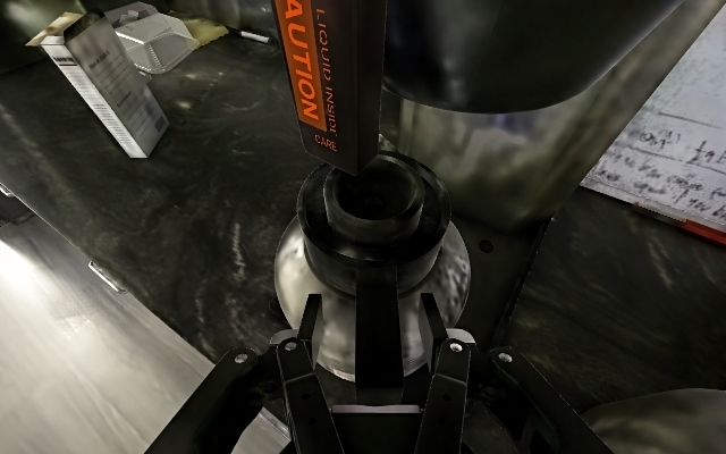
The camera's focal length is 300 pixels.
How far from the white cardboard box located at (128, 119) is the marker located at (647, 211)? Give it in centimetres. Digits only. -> 74.6
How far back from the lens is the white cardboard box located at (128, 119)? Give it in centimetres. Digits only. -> 44.3
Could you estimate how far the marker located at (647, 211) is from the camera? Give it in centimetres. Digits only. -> 40.2
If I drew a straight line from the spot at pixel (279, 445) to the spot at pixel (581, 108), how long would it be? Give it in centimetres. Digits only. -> 115.9
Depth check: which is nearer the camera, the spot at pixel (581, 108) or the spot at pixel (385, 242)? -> spot at pixel (385, 242)
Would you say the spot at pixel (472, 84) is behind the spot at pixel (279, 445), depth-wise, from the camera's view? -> no
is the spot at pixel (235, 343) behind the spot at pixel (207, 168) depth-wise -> no
